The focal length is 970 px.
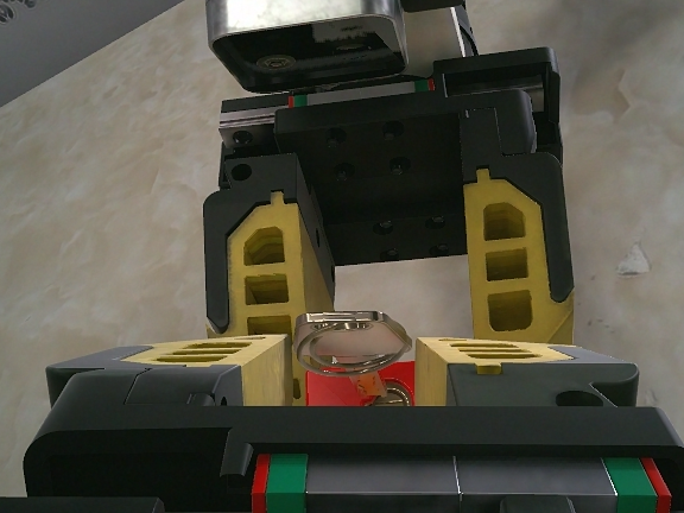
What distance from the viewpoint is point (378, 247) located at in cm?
30.8

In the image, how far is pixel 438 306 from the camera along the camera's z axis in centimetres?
41.0

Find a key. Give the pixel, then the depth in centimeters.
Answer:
[356,346], 19.1 centimeters

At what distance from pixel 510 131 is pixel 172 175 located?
0.370 metres

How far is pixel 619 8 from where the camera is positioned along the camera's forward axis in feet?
1.600

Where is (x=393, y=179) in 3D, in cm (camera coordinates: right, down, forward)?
(1.5, -2.3, 28.7)

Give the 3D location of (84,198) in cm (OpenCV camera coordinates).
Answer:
(-16.4, -3.7, 62.2)

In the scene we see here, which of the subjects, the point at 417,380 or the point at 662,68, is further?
the point at 662,68

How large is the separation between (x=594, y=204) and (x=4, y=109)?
541 millimetres

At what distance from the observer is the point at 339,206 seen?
29.7cm

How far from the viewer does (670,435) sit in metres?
0.101

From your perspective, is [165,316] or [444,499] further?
[165,316]

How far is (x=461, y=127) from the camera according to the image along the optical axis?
25.3 centimetres

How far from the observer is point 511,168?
9.76 inches

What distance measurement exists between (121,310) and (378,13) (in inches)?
13.78

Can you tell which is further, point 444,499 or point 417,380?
point 417,380

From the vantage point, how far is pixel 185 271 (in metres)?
0.516

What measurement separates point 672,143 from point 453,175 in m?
0.166
